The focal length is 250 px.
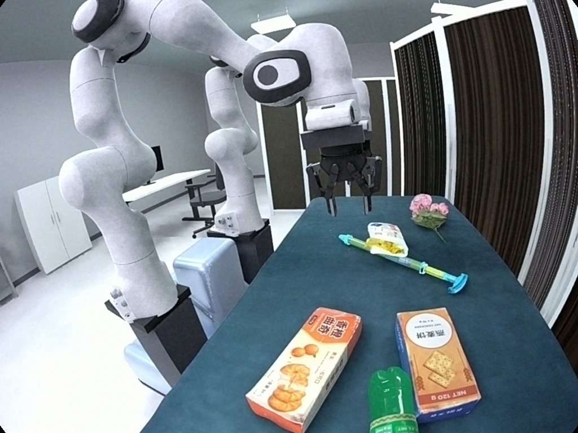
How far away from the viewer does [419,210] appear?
2.715 feet

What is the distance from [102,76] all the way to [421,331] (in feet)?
2.50

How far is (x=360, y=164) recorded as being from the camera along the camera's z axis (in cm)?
40.0

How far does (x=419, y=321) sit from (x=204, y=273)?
0.58 m

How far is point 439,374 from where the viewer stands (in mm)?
250

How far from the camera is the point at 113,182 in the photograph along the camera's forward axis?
37.9 cm

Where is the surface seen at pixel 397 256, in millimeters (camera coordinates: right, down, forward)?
(285, 104, 596)

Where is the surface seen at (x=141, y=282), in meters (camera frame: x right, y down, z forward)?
(-0.322, 0.145, 0.459)

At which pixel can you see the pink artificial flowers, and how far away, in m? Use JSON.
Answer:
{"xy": [420, 204], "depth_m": 0.838}

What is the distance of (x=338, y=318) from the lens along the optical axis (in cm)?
40.4

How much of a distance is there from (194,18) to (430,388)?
67.7 centimetres

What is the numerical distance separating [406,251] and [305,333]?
35.7 centimetres

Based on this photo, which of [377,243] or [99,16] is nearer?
[99,16]

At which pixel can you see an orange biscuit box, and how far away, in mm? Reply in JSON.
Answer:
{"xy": [298, 391], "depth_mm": 274}

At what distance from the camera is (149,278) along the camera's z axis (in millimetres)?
471

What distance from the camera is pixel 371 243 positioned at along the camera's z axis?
1.975 feet

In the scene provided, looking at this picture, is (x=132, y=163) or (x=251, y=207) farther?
(x=251, y=207)

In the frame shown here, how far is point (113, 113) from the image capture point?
0.38m

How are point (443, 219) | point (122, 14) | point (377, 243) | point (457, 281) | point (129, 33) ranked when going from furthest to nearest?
point (443, 219) → point (377, 243) → point (457, 281) → point (129, 33) → point (122, 14)

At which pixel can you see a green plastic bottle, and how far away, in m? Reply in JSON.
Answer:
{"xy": [392, 396], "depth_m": 0.229}
